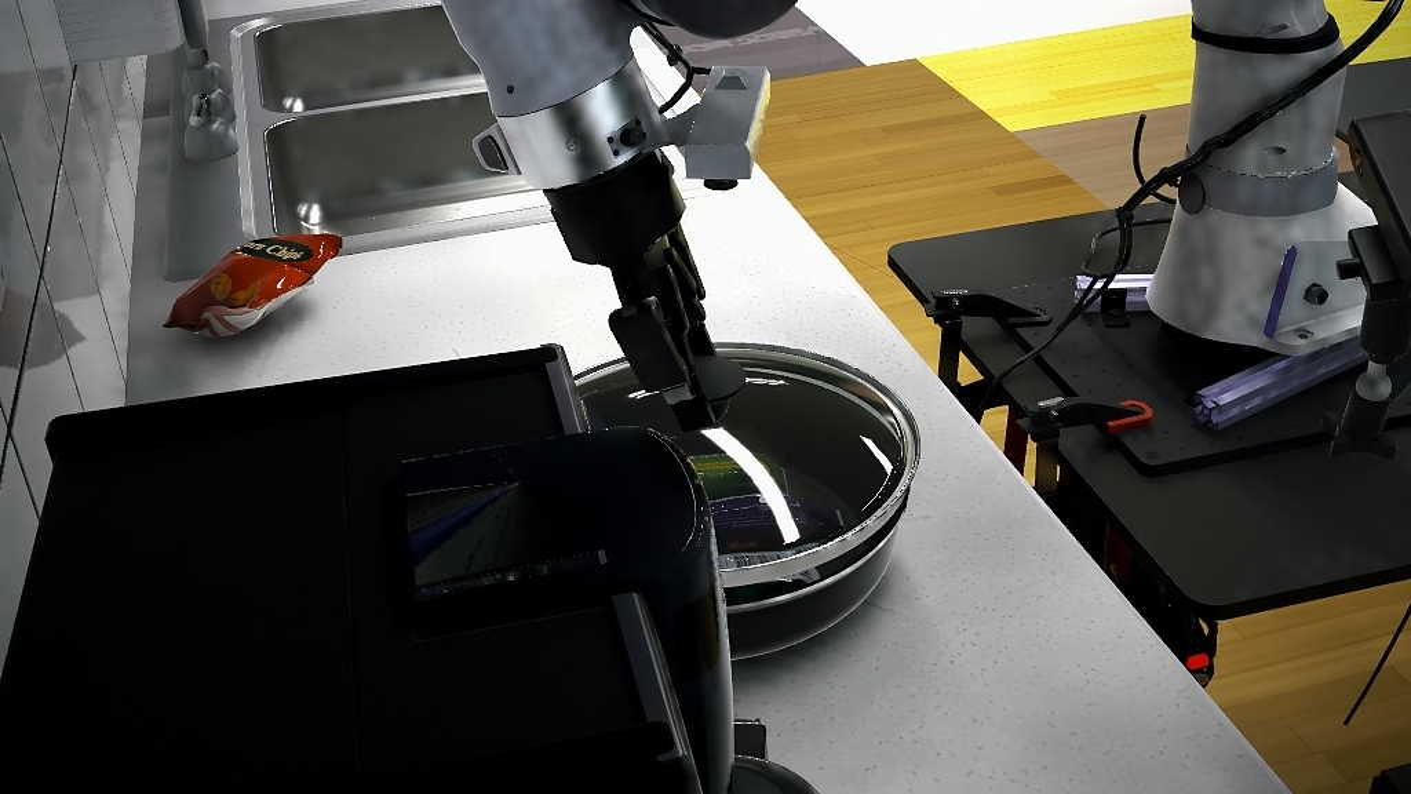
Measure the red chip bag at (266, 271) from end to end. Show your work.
True span ~ 14.9 cm
Edges: (180, 328), (327, 233)
Span in pixels = sqrt((327 - 180)**2 + (328 - 233)**2) = 175 px
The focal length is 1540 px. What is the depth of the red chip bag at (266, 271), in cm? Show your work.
Distance from the camera = focal length * true span / span in pixels = 1540 * 14.9 / 175 = 131.1 cm
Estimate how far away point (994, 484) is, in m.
1.090
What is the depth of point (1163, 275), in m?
1.274
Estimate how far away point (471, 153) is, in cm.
187.5
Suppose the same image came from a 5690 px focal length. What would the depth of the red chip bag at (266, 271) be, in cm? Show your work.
Distance from the camera = focal length * true span / span in pixels = 5690 * 14.9 / 175 = 484.5 cm
